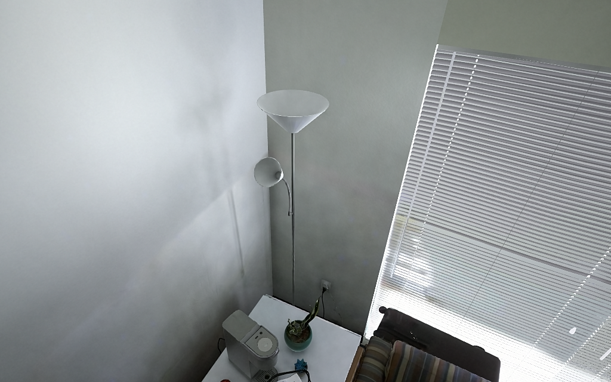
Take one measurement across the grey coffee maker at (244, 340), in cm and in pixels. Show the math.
Physical span ≈ 28.8 cm
Opposite edges: (223, 321), (272, 367)
Span in the image = √((272 − 223)² + (367 − 321)²) = 67 px
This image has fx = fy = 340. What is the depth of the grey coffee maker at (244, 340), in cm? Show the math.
Distance = focal length × physical span / span in the image = 340 × 28.8 / 67 = 146.1 cm
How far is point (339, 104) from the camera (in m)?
1.574
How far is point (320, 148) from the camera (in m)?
1.748
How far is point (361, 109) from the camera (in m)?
1.538
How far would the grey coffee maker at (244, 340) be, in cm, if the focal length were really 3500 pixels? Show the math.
Distance = focal length × physical span / span in the image = 3500 × 28.8 / 67 = 1504.5 cm
